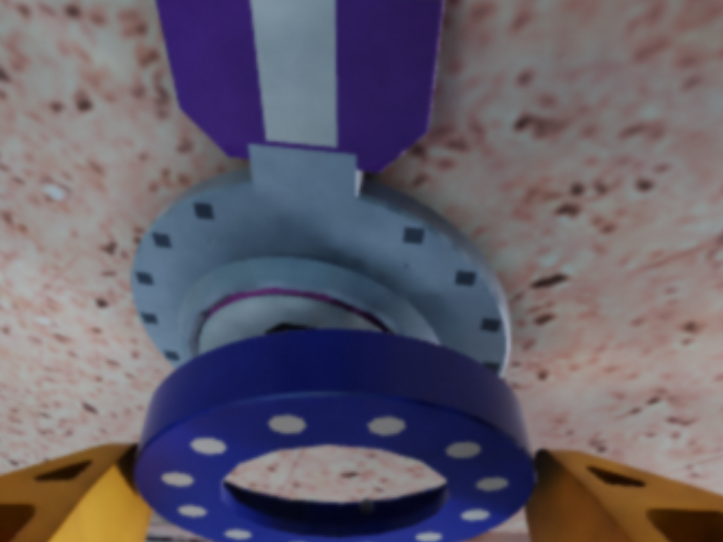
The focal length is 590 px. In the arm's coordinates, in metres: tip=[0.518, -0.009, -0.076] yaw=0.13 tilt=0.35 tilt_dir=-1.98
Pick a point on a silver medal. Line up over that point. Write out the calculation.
Silver medal: pixel (317, 51)
Spot straight below the gripper: (352, 391)
Error right in the picture ≈ -0.008 m
Error up in the picture ≈ 0.057 m
Picture right, in the arm's axes = (cos(yaw), sin(yaw)) = (cos(0.13), sin(0.13)) = (0.992, 0.130)
Picture up, in the arm's axes = (-sin(yaw), cos(yaw)) = (-0.130, 0.992)
Move = error right × picture right + error up × picture up = -0.008 × (0.992, 0.130) + 0.057 × (-0.130, 0.992) = (-0.015, 0.056) m
New position = tip + move = (0.518, -0.009) + (-0.015, 0.056) = (0.503, 0.047) m
Length of the move = √((-0.015)² + 0.056²) = 0.058 m
Lined up before the move (within 0.02 m)? 0.058 ≥ 0.02, so no
